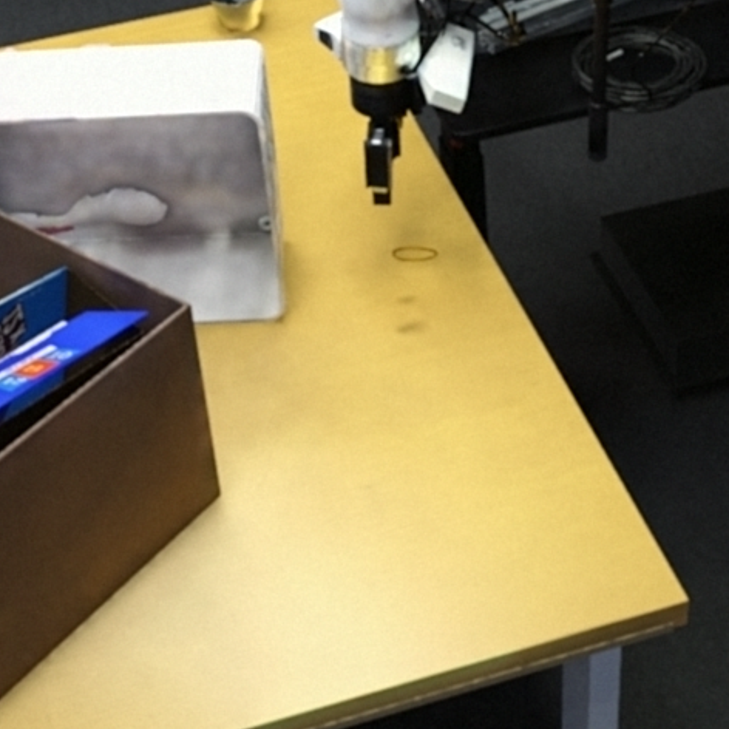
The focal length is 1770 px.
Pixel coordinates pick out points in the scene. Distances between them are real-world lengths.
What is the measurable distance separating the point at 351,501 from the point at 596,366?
4.169ft

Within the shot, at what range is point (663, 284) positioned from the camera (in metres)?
2.969

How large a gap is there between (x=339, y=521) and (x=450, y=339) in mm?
297

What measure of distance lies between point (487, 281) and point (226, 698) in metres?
0.644

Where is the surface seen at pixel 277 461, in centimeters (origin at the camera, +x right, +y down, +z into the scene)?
(-9.3, 10.2, 189.0)

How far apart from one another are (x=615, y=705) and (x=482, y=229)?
1108mm

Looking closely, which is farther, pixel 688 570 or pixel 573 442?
pixel 688 570

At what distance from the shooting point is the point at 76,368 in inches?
72.39

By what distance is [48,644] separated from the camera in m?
1.709

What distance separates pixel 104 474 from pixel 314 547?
0.798 ft

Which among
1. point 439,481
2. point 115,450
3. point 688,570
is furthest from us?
point 688,570

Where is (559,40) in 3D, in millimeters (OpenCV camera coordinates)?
(271, -449, 2429)

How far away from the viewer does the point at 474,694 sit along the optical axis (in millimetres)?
2551

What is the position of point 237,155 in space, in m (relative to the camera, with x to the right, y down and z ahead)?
(-0.151, -0.248, 2.089)

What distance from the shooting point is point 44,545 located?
1.642 meters

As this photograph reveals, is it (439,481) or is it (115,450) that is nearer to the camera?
(115,450)

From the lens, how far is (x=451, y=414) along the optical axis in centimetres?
192.3

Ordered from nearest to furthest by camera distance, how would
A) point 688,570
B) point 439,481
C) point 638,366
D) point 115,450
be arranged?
point 115,450 → point 439,481 → point 688,570 → point 638,366

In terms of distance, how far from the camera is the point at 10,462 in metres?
1.555

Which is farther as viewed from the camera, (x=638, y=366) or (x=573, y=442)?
(x=638, y=366)

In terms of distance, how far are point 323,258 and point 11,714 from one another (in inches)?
27.77

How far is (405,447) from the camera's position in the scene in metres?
1.892

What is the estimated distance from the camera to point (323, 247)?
7.054ft
